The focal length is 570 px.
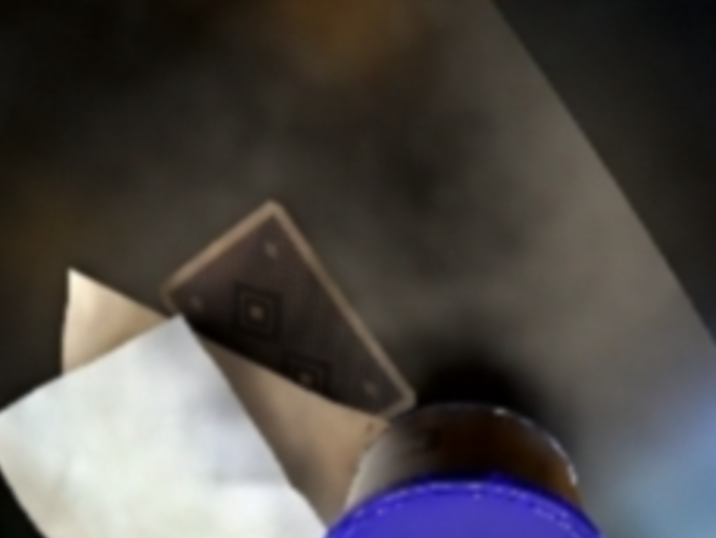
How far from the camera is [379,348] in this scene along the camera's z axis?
20.2 cm

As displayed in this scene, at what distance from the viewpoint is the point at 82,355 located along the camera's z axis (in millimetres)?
228

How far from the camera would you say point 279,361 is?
0.211m

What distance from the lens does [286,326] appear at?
0.208 meters

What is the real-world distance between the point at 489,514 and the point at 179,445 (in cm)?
13.0

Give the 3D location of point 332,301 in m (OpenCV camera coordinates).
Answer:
(-0.009, 0.012, 0.202)

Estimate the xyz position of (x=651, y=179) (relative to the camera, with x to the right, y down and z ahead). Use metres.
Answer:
(0.251, -0.074, 0.442)

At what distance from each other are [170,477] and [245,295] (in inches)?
3.43

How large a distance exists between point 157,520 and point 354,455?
0.101 metres

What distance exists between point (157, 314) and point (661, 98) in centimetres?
42.9

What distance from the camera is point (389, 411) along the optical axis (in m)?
0.206

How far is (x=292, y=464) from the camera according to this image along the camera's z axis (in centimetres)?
21.8

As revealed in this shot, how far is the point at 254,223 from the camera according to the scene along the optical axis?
202 millimetres

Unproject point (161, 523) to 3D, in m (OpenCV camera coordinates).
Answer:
(-0.092, 0.113, 0.232)

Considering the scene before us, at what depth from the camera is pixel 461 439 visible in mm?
175

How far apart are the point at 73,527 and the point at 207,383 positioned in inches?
5.30

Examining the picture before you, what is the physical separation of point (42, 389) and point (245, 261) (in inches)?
4.84

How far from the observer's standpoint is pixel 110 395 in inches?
8.70
